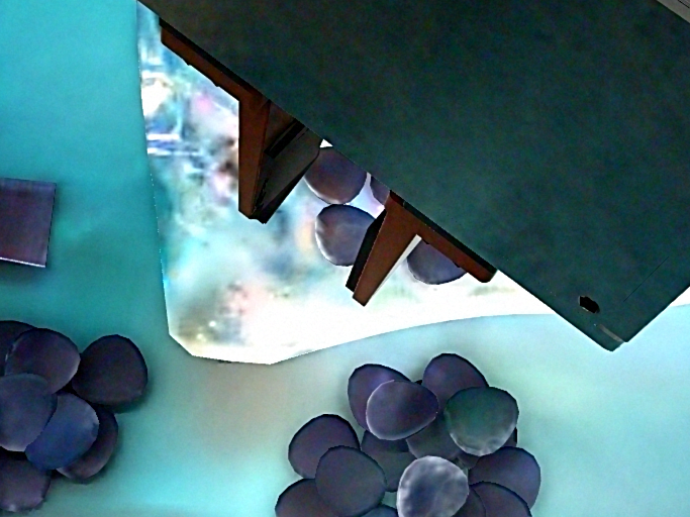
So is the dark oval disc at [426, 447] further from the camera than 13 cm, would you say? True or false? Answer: True.
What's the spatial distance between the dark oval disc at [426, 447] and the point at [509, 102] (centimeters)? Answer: Roughly 14.7 cm.
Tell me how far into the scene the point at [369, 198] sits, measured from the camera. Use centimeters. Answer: Roughly 33.3 cm.
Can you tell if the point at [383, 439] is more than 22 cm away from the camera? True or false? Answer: True.
